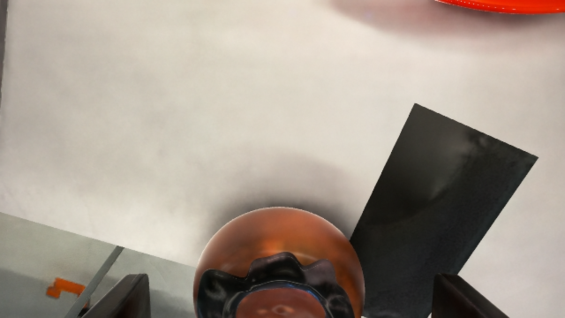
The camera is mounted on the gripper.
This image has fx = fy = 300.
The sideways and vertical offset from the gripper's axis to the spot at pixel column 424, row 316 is 2 in to the right and 1 in down.
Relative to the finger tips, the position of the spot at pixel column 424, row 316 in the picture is lower.
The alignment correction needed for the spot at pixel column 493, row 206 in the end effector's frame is 3 in to the right and 1 in up.
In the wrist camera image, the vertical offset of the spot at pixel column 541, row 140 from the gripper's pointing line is 2 in up.
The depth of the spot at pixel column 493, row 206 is 5 in.
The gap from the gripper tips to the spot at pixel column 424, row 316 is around 3 in.
